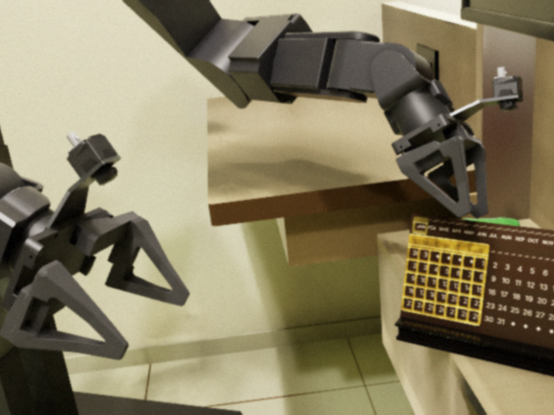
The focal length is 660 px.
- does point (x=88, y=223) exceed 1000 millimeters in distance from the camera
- no
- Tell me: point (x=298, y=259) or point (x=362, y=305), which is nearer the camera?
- Pretty sure it's point (x=298, y=259).
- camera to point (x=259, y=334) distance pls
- Roughly 1961 millimeters from the viewpoint.
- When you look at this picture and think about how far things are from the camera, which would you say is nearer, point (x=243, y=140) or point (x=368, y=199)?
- The nearer one is point (x=368, y=199).
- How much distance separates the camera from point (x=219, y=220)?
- 981 millimeters from the camera.
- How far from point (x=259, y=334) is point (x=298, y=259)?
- It's about 949 millimeters.
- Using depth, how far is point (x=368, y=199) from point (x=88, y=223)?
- Approximately 561 millimeters.
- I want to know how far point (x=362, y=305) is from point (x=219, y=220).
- ~1081 millimeters
